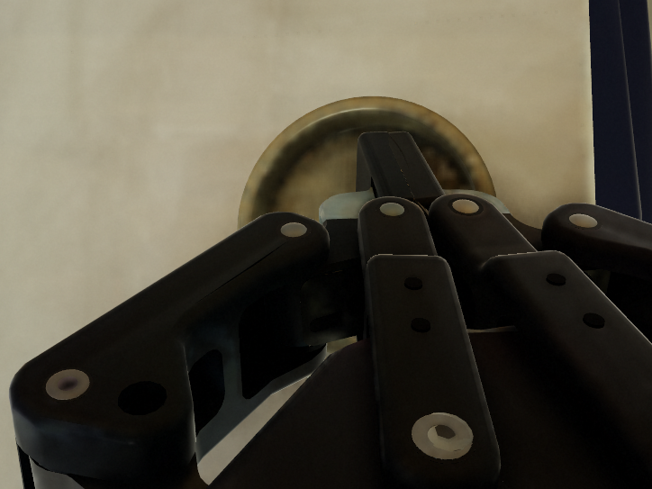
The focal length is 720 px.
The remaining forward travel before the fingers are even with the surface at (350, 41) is 0.023 metres.
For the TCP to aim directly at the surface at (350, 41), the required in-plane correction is 0.005 metres left and 0.026 metres up.
